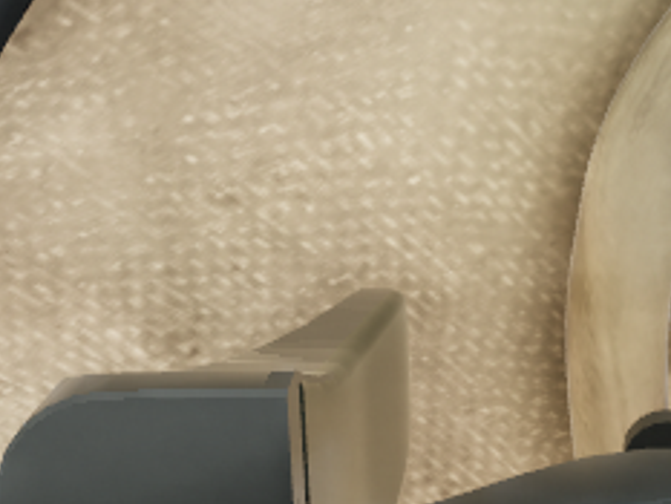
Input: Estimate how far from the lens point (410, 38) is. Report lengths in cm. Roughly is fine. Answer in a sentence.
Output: In this image, the depth of point (410, 38) is roughly 17cm.
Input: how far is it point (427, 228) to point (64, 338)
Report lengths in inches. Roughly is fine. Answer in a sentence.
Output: The vector from point (427, 228) to point (64, 338) has a length of 2in.
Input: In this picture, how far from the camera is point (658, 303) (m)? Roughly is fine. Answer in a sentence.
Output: In this image, the depth of point (658, 303) is roughly 0.17m.
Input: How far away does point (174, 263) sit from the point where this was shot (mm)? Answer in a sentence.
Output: The distance from the camera to point (174, 263) is 190mm.
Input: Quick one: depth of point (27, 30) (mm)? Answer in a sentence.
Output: Point (27, 30) has a depth from the camera of 164mm.
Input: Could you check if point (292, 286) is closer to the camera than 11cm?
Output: no
